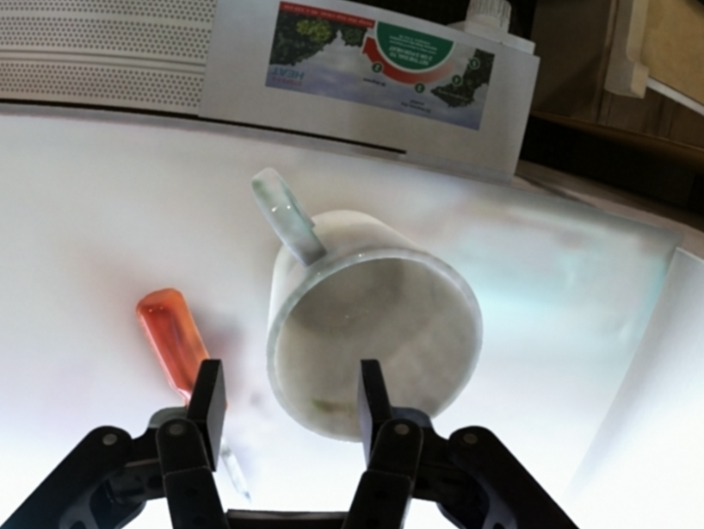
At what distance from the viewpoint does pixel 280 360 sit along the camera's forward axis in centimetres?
22.8

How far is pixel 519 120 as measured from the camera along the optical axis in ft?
1.505

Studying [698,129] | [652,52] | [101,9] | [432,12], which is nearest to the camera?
[101,9]

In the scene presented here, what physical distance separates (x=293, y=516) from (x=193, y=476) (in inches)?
1.00

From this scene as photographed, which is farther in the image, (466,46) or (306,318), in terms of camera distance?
(466,46)

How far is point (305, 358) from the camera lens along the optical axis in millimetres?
263

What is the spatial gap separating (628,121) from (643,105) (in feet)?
0.125

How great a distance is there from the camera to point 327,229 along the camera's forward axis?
0.791ft

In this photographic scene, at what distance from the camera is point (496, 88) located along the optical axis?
0.443 meters

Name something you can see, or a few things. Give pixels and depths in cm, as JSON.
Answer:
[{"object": "screwdriver", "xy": [174, 317], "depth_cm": 26.5}, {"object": "white mug", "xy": [363, 276], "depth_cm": 30.4}]

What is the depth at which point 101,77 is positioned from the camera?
1.199ft

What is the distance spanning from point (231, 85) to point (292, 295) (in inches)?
10.55

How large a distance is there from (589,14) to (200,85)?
72.8cm

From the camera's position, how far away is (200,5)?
36.4 cm

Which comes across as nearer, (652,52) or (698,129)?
(652,52)

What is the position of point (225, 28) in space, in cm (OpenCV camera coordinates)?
(-10.0, -19.6, 37.5)

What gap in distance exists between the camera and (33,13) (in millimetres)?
329

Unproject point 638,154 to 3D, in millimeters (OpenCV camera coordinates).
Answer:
(783, -296, 1202)
